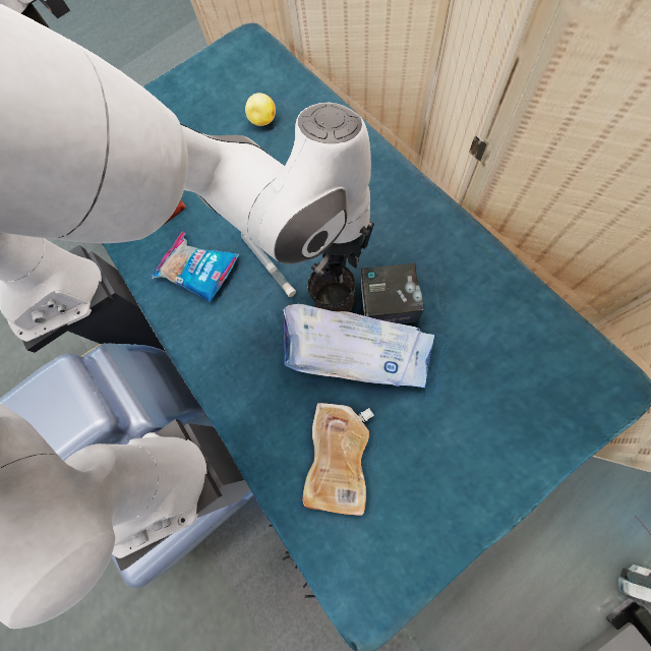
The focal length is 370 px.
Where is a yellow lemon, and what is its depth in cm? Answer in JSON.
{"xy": [262, 114], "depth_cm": 90.1}
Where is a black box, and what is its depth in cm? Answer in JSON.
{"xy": [390, 297], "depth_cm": 69.4}
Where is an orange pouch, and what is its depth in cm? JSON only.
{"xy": [335, 469], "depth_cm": 65.2}
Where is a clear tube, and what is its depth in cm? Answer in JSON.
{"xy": [253, 246], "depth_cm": 82.0}
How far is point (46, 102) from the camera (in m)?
0.165
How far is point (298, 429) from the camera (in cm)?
70.2
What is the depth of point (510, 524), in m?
0.617
